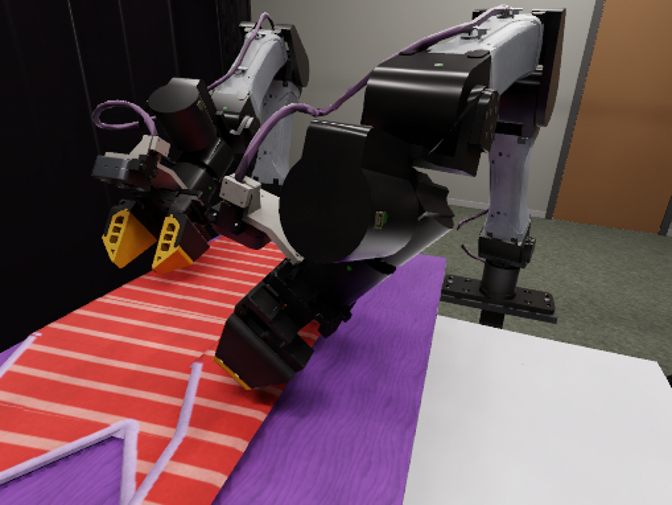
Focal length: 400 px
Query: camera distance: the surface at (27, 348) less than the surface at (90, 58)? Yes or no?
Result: Yes.
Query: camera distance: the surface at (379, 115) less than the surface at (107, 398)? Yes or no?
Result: Yes.
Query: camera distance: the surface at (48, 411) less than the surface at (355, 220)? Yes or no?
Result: No.
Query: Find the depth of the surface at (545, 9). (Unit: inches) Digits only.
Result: 14.1
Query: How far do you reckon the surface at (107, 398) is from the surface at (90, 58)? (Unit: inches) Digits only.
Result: 61.6
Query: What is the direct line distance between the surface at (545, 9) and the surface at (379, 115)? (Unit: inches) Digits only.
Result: 9.9
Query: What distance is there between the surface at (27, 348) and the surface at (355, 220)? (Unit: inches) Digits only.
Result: 13.7
